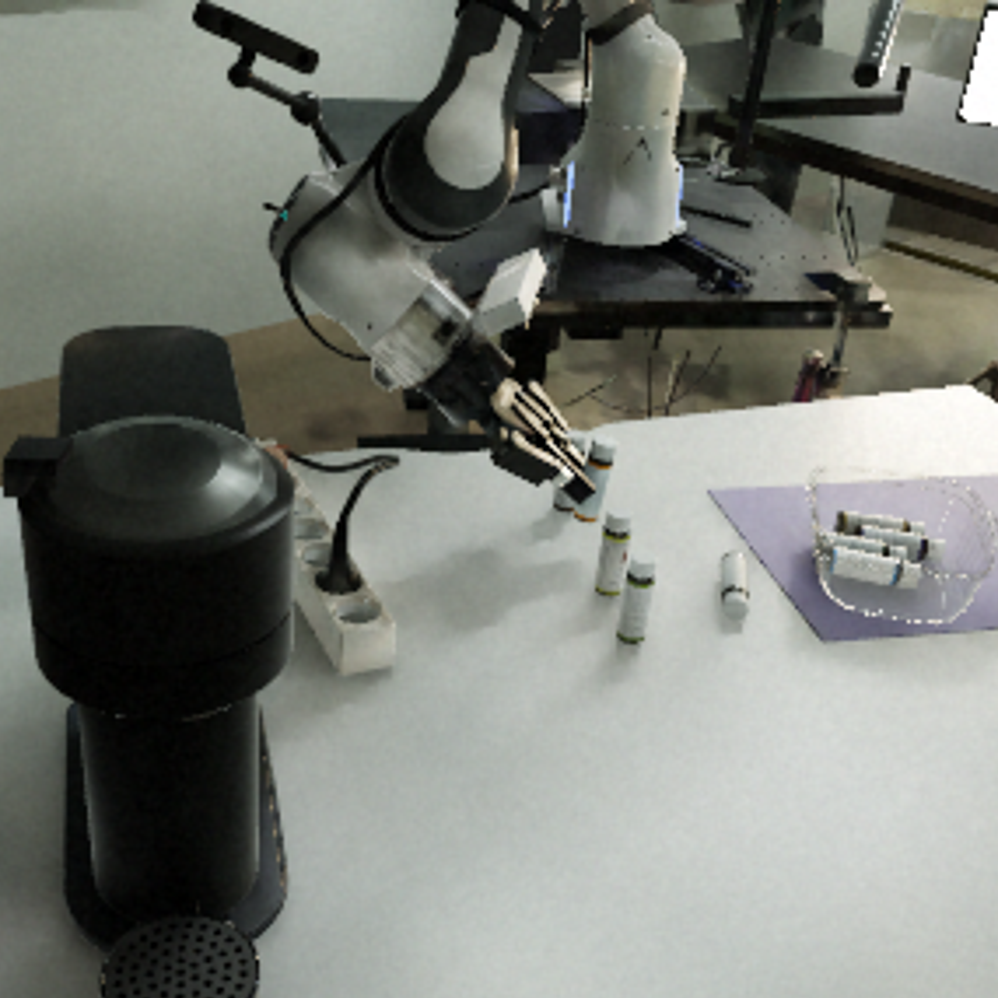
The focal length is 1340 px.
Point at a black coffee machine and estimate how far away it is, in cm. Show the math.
Location: (194, 600)
Endpoints: (59, 692), (286, 659)
Apparent size = sqrt((286 - 59)^2 + (692 - 659)^2) = 229 px
True size ≈ 11.5 cm
Depth = focal length * true size / apparent size = 1340 * 11.5 / 229 = 67.3 cm
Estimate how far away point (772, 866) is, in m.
0.889
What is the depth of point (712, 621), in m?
1.132
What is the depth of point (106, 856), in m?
0.783
